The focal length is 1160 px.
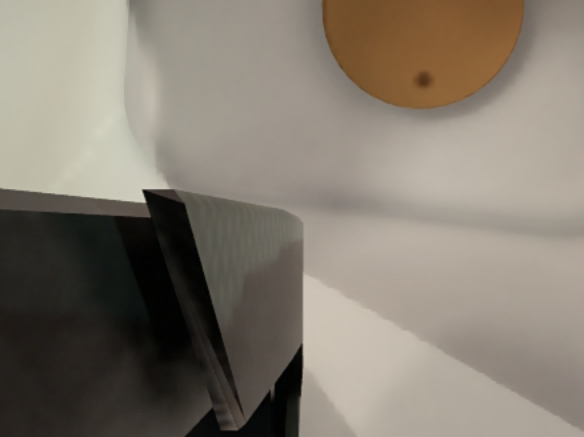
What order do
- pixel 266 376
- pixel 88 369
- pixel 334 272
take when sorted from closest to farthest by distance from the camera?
1. pixel 88 369
2. pixel 266 376
3. pixel 334 272

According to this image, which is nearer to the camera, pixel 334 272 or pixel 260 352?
pixel 260 352

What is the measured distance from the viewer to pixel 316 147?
6.51 inches

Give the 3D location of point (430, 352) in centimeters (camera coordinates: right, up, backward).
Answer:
(1.6, -1.6, -13.4)

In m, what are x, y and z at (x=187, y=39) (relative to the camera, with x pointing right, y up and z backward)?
(-0.014, 0.025, -0.161)

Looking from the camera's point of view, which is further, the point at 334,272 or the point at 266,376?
the point at 334,272

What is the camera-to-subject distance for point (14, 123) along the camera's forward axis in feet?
0.390

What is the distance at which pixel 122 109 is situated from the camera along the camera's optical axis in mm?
162

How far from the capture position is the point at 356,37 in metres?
0.155

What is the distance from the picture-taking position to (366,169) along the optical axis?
166mm

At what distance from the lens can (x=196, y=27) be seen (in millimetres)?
160

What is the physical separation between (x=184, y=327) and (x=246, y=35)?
0.118m

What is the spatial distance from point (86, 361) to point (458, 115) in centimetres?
13.6

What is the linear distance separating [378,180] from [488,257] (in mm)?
20

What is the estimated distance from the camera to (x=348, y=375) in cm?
12.7

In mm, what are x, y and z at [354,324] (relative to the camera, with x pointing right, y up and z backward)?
(7, -13, -138)

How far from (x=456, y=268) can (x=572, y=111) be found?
0.029 m

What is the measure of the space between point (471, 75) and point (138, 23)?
0.150 ft

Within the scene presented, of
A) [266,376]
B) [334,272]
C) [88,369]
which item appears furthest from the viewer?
[334,272]

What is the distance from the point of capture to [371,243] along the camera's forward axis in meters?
0.158

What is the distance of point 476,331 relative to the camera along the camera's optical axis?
139mm
